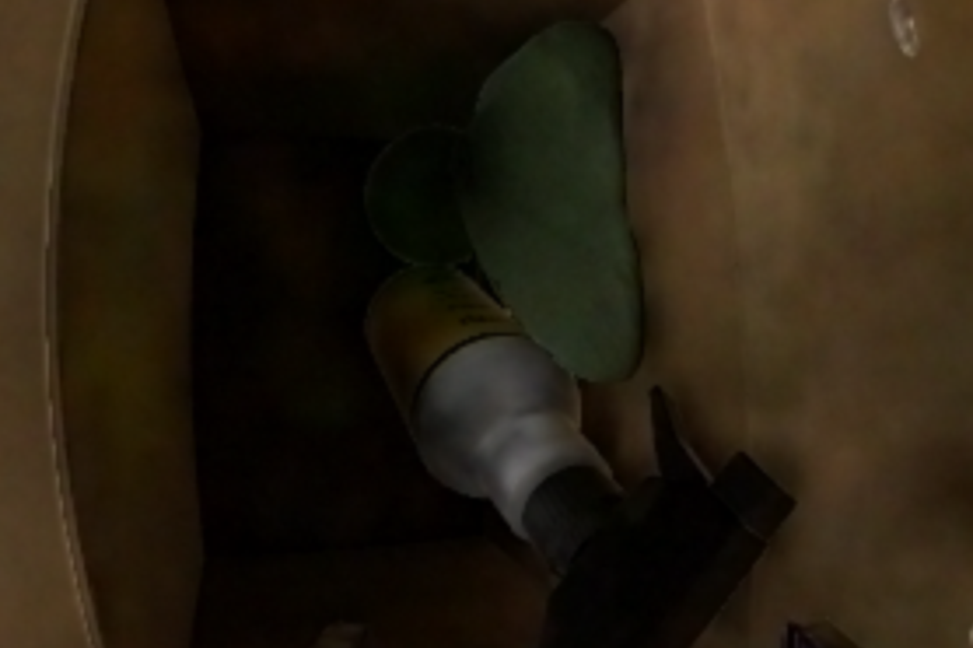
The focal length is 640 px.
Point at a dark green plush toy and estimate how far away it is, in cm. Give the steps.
Location: (579, 260)
Opposite edges: (527, 42), (560, 367)
Size in the image = sqrt((560 - 527)^2 + (367 - 42)^2) = 327 px
True size ≈ 10.8 cm
Depth = focal length * true size / size in the image = 640 * 10.8 / 327 = 21.1 cm
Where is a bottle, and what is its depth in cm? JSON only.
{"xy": [449, 338], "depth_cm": 23.8}
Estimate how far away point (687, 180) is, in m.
0.18
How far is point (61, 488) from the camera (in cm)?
9.2
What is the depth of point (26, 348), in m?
0.09
